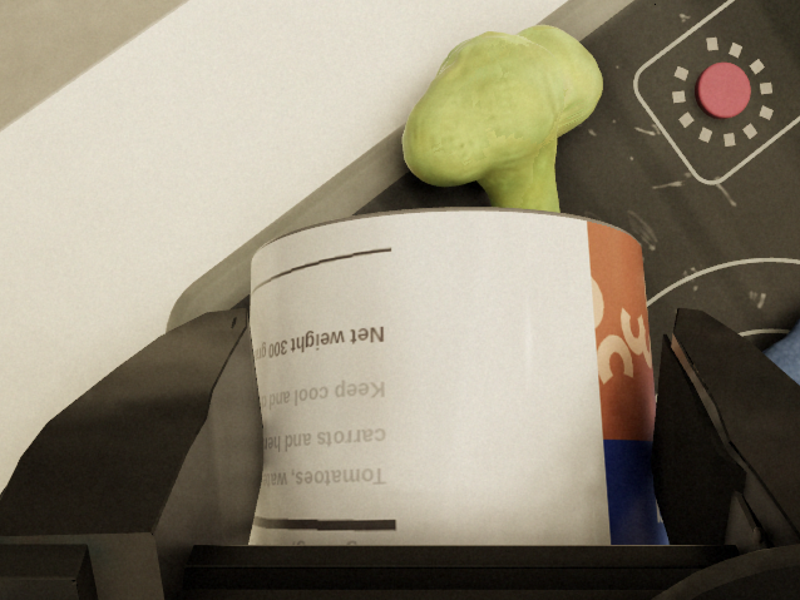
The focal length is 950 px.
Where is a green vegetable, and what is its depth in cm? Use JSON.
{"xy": [489, 133], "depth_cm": 15.9}
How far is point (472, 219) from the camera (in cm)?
12.4
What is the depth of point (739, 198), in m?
0.195
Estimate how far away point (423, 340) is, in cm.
12.1
